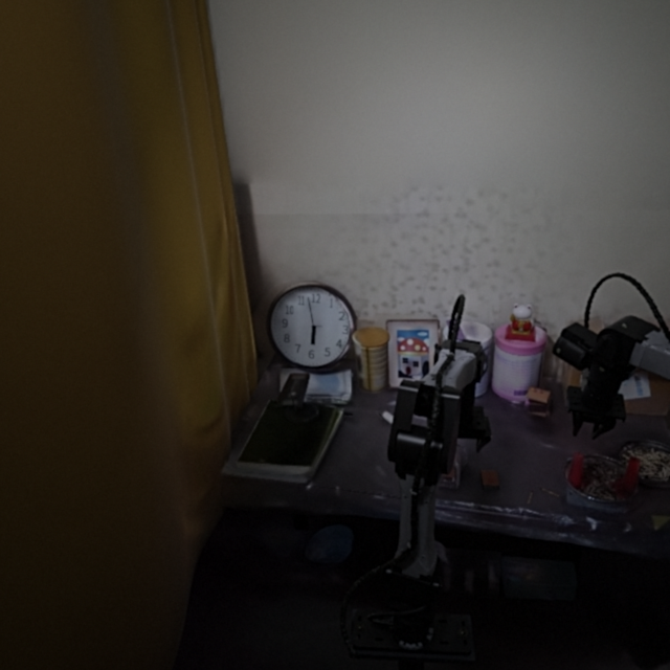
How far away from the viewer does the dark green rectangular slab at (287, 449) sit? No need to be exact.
It's roughly 1.5 meters from the lens.

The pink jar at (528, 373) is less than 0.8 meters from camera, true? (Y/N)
N

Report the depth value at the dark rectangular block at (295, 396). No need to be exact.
I'd say 1.6 meters.

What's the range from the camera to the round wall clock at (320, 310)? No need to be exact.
Roughly 1.7 meters.

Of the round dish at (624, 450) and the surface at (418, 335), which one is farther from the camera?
Farther: the surface at (418, 335)

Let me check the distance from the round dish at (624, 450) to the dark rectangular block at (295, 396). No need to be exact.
Straight line: 0.8 meters.

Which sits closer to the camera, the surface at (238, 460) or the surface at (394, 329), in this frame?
The surface at (238, 460) is closer to the camera.

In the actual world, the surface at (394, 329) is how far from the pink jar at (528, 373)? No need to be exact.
It's about 0.4 meters.

